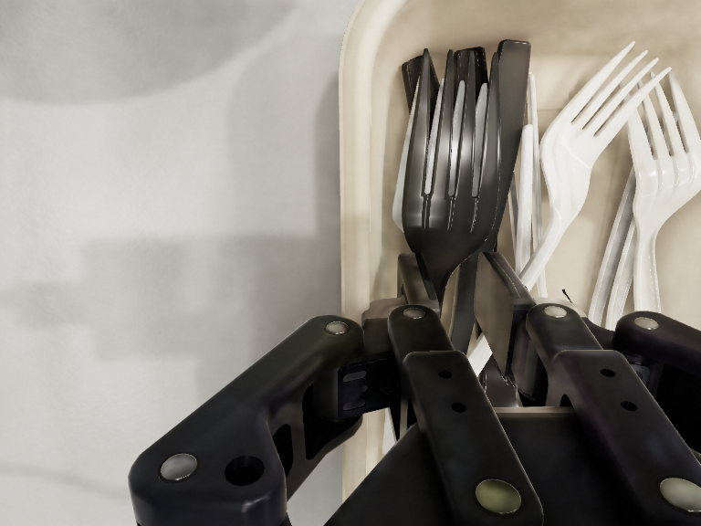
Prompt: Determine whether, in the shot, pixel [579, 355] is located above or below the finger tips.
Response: Below

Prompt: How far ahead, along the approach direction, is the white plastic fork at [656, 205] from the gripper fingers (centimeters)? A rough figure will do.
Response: 2 cm

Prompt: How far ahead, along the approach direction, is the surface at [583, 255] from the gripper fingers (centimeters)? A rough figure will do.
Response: 4 cm

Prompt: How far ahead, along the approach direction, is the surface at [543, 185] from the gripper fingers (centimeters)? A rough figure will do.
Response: 3 cm

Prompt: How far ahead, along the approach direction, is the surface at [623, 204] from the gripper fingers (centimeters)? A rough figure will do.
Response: 3 cm

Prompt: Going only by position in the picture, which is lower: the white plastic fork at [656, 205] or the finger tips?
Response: The finger tips

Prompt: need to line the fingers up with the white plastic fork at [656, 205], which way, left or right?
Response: Right

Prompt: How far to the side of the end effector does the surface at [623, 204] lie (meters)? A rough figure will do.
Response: 0.07 m right

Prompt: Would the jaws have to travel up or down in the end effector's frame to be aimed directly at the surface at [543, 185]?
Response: Up

